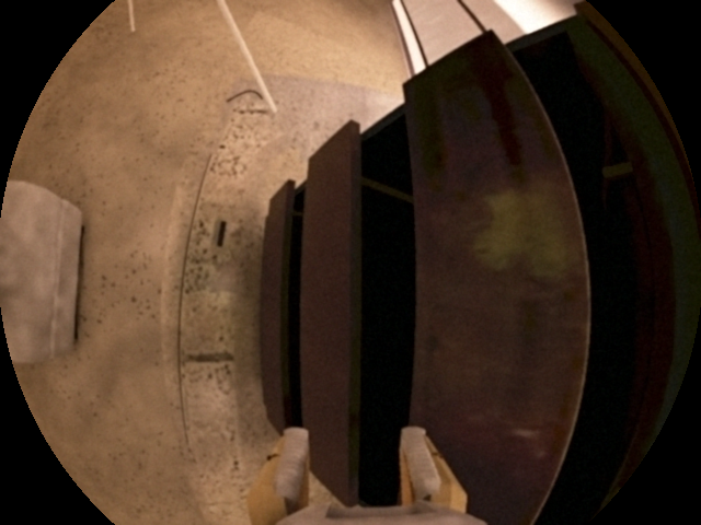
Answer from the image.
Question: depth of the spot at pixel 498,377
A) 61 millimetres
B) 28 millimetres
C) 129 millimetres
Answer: C

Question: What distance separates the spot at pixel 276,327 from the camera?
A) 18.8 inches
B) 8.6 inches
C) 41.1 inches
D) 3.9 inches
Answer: A

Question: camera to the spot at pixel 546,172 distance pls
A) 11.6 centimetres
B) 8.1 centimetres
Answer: A

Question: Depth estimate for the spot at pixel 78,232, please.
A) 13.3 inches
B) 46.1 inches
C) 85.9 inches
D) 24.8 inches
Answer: A

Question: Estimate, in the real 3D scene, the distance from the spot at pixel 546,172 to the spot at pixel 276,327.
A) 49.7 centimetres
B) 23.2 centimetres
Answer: A

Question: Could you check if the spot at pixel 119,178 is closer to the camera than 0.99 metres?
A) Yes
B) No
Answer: A

